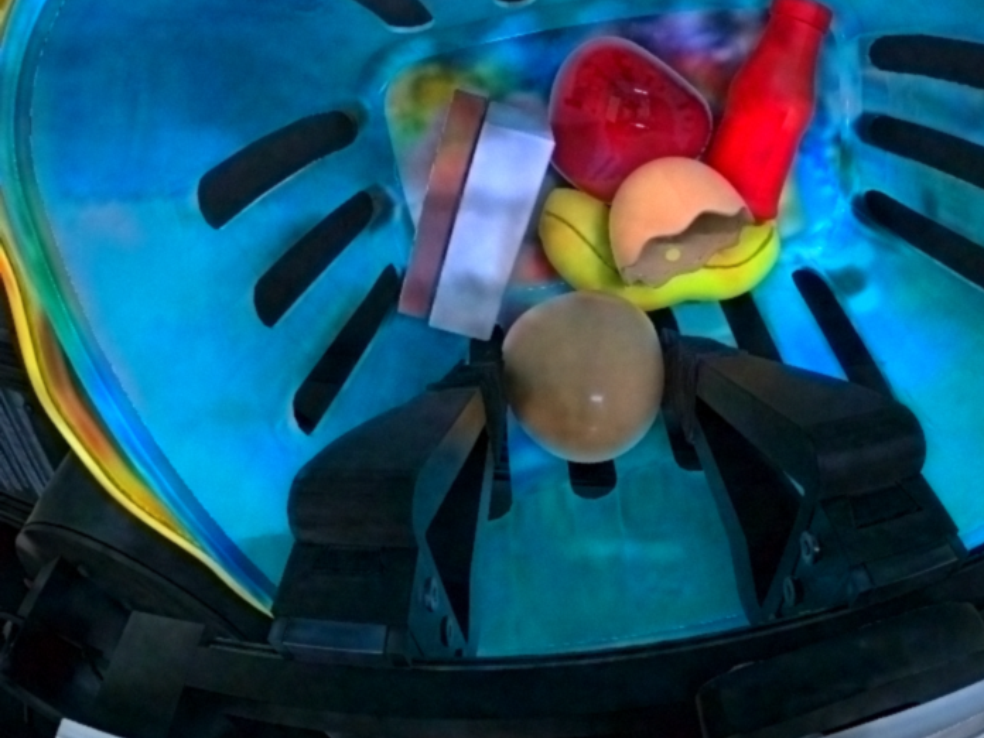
Lining the jaws up with the rectangular block near <422, 277> requires a translation of 48 mm left and 3 mm up.
Moving straight along its axis, the tool tip reaches the level of the rectangular block near <422, 277> after 37 mm.
